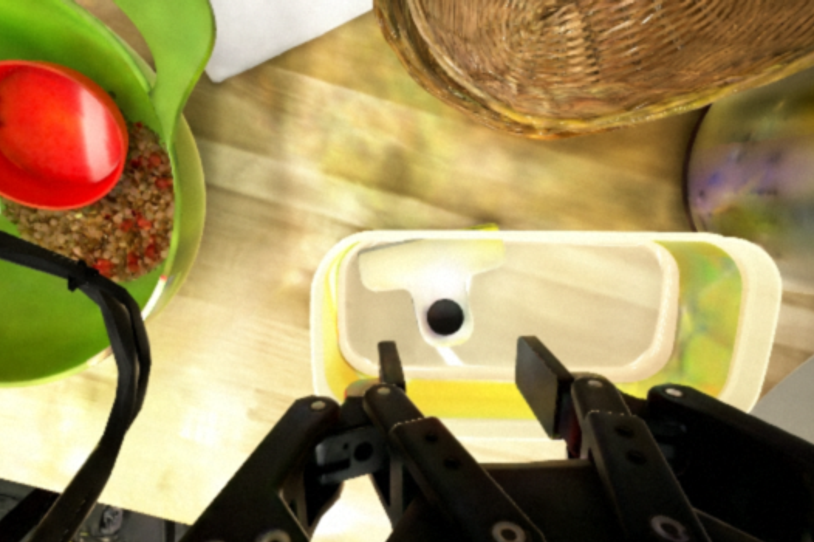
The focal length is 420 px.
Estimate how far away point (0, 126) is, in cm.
22.9
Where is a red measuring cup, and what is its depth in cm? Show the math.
Location: (5, 107)
Endpoints: (2, 60), (2, 196)
Apparent size = 196 − 60 = 136 px
True size ≈ 6.6 cm
Distance from the camera = focal length × true size / apparent size = 420 × 6.6 / 136 = 20.4 cm
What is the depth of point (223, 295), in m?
0.285
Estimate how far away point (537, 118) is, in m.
0.181
